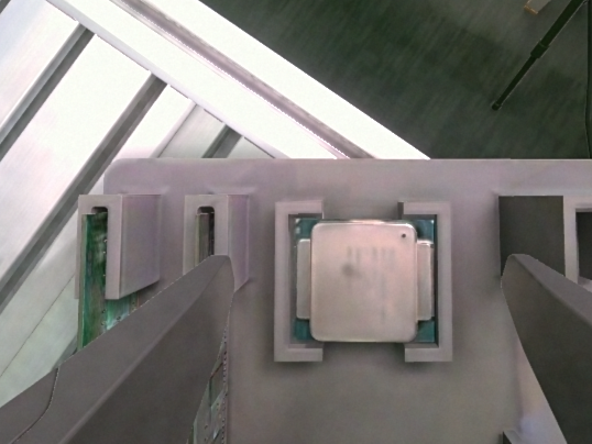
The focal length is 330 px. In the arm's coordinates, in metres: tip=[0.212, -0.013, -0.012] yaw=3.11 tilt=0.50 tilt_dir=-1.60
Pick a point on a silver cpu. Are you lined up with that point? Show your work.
Silver cpu: pixel (373, 272)
Where the gripper would land: (360, 247)
Error right in the picture ≈ 0.004 m
Error up in the picture ≈ -0.009 m
Picture right, in the arm's axes = (cos(yaw), sin(yaw)) = (cos(3.11), sin(3.11)) = (-1.000, 0.032)
Picture up, in the arm's axes = (-sin(yaw), cos(yaw)) = (-0.032, -1.000)
Move = error right × picture right + error up × picture up = 0.004 × (-1.000, 0.032) + (-0.009) × (-0.032, -1.000) = (-0.004, 0.009) m
Goal = tip + move = (0.212, -0.013) + (-0.004, 0.009) = (0.208, -0.004) m
Length of the move = √((-0.004)² + 0.009²) = 0.010 m
Lined up (within 0.02 m)? 0.010 < 0.02, so yes
